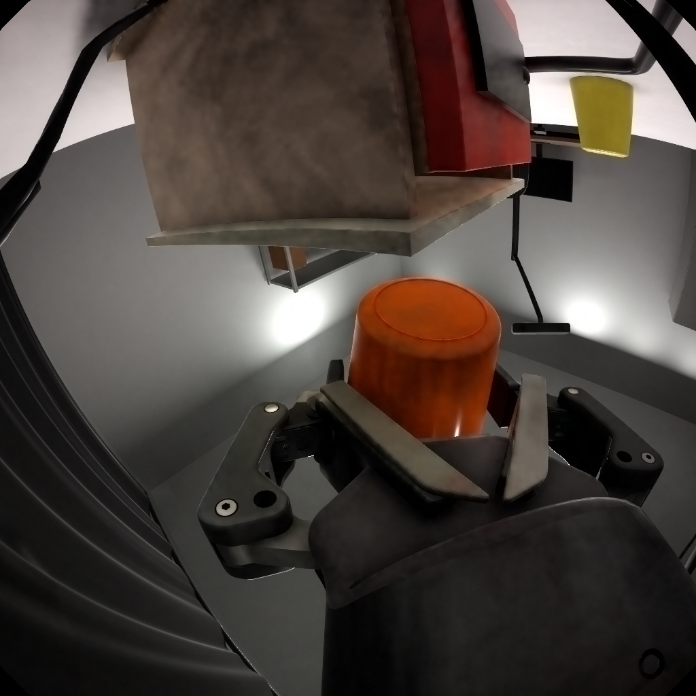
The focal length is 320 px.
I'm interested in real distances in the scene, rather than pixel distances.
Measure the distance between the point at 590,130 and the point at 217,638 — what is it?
5.261 feet

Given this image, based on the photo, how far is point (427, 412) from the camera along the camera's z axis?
0.376 feet

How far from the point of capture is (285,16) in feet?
0.16

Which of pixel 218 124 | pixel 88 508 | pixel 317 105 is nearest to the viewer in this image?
pixel 317 105

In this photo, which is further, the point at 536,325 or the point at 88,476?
the point at 88,476

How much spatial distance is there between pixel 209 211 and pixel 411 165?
85mm

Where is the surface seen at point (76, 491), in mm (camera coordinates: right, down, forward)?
(-788, 417, 643)

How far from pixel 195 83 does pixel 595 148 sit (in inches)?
14.25

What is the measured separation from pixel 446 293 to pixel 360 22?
10.5 centimetres

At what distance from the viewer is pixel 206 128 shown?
87 mm

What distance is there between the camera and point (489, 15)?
1.87 inches

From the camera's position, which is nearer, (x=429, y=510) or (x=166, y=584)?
(x=429, y=510)

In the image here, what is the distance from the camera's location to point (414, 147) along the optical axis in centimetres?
6.0

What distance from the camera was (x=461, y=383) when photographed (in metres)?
0.11

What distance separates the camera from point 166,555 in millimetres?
1102

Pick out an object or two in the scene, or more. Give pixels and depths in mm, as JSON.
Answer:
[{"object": "yellow cup", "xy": [597, 113], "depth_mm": 195}]

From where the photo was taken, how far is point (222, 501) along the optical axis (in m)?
0.07

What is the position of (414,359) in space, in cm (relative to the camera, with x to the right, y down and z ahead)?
(2.2, 0.4, 10.4)
